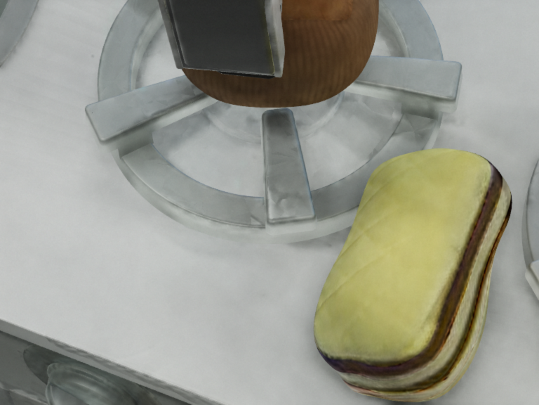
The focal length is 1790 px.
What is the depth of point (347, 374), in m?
0.603
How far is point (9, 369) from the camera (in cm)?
70.7
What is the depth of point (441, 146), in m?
0.670
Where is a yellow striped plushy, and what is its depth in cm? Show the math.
Position in the image: (429, 301)
Edges: (381, 398), (439, 148)
Size in pixels = sqrt((439 - 381)^2 + (398 - 148)^2) = 257 px
Actual size ≈ 8.8 cm
Distance = focal length * actual size / size in pixels = 1790 * 8.8 / 257 = 61.3 cm
